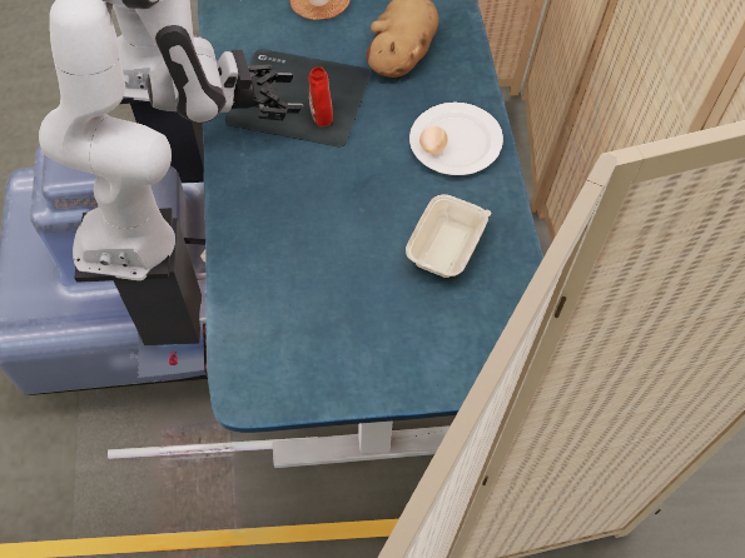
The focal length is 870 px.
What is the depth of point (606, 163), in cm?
73.1
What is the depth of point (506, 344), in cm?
65.9
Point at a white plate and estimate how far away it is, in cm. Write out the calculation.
Pixel: (461, 126)
Endpoints: (409, 138), (503, 138)
Size in pixels = 503 - 409 = 94 px
True size ≈ 20.7 cm
Distance = focal length × true size / size in pixels = 870 × 20.7 / 94 = 191.6 cm
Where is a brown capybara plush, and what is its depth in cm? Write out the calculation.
Pixel: (402, 41)
Endpoints: (379, 16), (424, 55)
Size in pixels = √((424 - 379)² + (55 - 16)²) = 60 px
True size ≈ 14.8 cm
Distance = focal length × true size / size in pixels = 870 × 14.8 / 60 = 214.6 cm
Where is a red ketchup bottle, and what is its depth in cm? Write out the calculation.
Pixel: (324, 109)
Endpoints: (315, 67), (323, 126)
Size in pixels = √((323 - 315)² + (126 - 67)²) = 60 px
True size ≈ 14.0 cm
Distance = focal length × true size / size in pixels = 870 × 14.0 / 60 = 203.0 cm
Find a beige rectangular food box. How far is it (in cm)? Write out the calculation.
Pixel: (443, 225)
Endpoints: (428, 271), (464, 200)
Size in pixels = √((464 - 428)² + (271 - 200)²) = 80 px
True size ≈ 17.3 cm
Distance = focal length × true size / size in pixels = 870 × 17.3 / 80 = 188.1 cm
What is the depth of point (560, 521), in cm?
194.4
